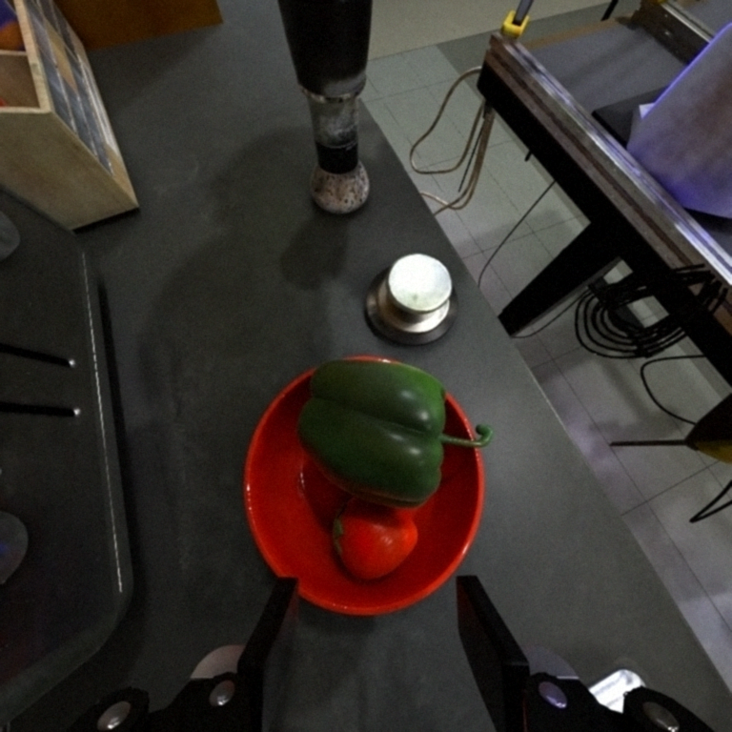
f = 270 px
depth from camera for the green bell pepper at (363,442)
A) 2.3 inches
B) 5.0 inches
C) 22.6 inches
D) 10.6 inches
B

For this image, determine the depth of the pepper grinder at (335,132).
A) 8.5 inches
B) 16.9 inches
A

What depth would a depth sensor at the camera report for the drain stopper at (424,304)?
A) 16.7 inches
B) 8.0 inches
B

What's the distance between the drain stopper at (424,304) and the red fruit at (364,533)?
A) 6.1 inches
B) 0.6 inches
C) 2.8 inches
D) 1.3 inches
A

Based on this photo, what's the distance between point (503,554) and the green bell pepper at (363,442)?
A) 4.0 inches
B) 6.1 inches
B

What's the depth to the red fruit at (364,533)?
A) 5.8 inches
B) 2.9 inches
A

How much distance separates the camera from point (27,179)?
A) 12.8 inches
B) 5.7 inches
C) 8.5 inches
C

